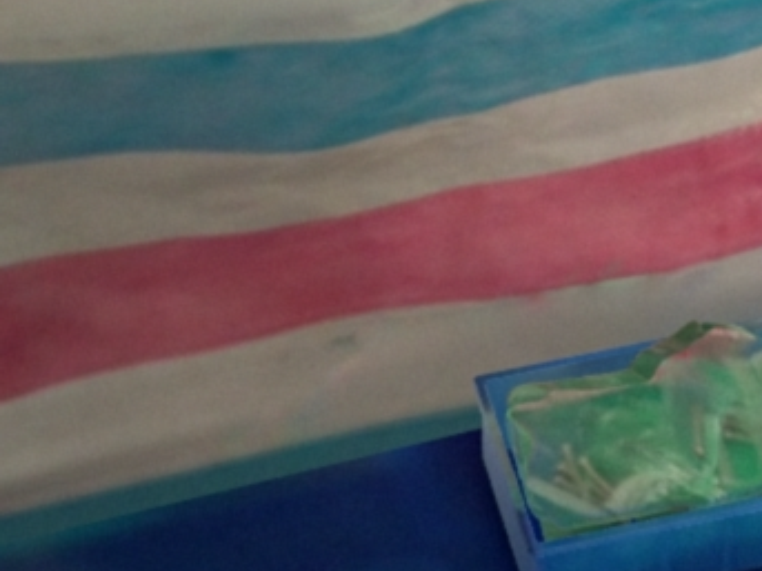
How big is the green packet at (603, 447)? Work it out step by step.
True size: about 7.1 cm
Endpoints: (515, 462), (677, 435)
Size in the image = sqrt((677 - 515)^2 + (462 - 435)^2) = 164 px
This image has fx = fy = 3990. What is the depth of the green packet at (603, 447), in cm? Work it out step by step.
Distance from the camera = focal length * true size / size in the image = 3990 * 7.1 / 164 = 172.7 cm
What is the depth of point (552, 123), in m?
1.663
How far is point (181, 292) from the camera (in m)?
1.692
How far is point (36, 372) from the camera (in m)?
1.696
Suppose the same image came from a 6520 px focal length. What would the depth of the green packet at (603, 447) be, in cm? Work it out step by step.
Distance from the camera = focal length * true size / size in the image = 6520 * 7.1 / 164 = 282.3 cm
